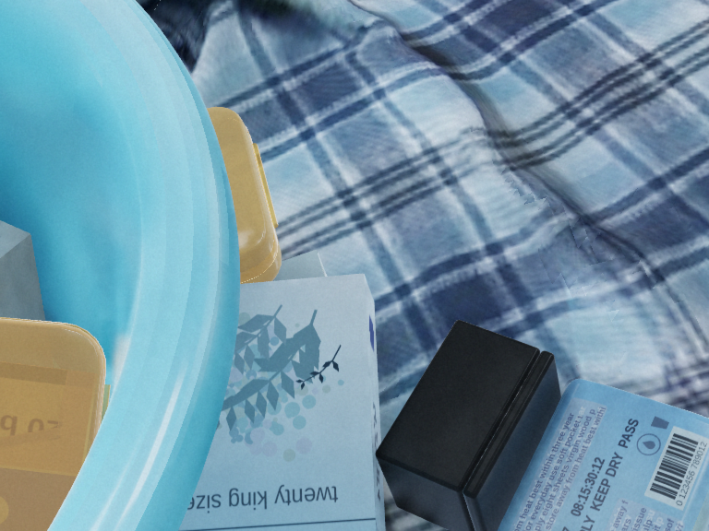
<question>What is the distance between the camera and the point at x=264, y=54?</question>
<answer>Approx. 17.3 inches.</answer>
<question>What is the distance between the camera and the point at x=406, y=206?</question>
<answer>Approx. 15.4 inches.</answer>
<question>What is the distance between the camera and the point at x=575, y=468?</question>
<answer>Approx. 12.0 inches.</answer>
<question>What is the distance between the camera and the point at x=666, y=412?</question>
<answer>Approx. 12.2 inches.</answer>
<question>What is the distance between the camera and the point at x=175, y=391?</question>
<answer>Approx. 8.9 inches.</answer>
